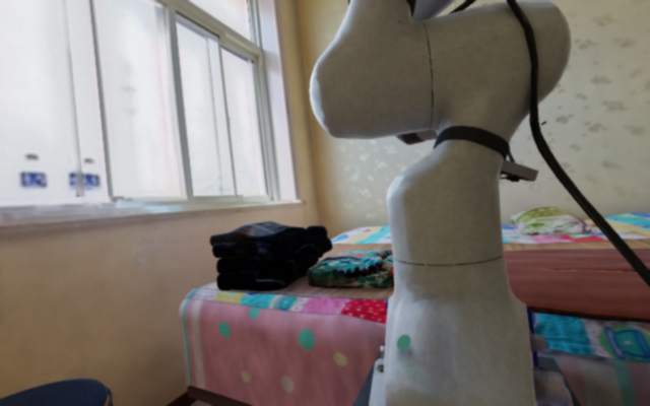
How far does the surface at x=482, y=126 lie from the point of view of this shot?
24.5 centimeters
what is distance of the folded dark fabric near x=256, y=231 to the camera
83.2 centimeters
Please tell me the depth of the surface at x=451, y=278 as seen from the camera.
25.1 centimeters
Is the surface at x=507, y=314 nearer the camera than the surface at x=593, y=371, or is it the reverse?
the surface at x=507, y=314
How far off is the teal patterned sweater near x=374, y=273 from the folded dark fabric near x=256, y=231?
36.8 centimeters
